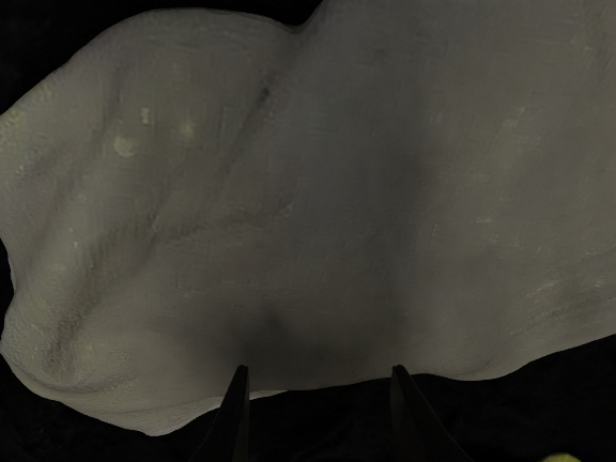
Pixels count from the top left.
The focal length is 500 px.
[request] Next: the spot at column 457, row 37 or the spot at column 379, row 292, which is closer to the camera?
[reply] the spot at column 457, row 37
[request] How far does the white cloth at column 213, row 199 lie from the point of view of this shot in inches?
[reply] 6.1 inches
[request] With the spot at column 443, row 5 as zero, what's the depth of the spot at column 195, row 215 in inches?
[reply] 1.0 inches
[request] Quick one: depth of the spot at column 232, row 176 in inches?
[reply] 5.9 inches
[request] How far is the spot at column 9, row 95 from where the picture was taken in inches?
[reply] 6.5 inches
[request] Estimate how far the spot at column 9, row 95 lies from the white cloth at column 213, row 199 in the physical scene. Report lengths in inches.
[reply] 3.1 inches
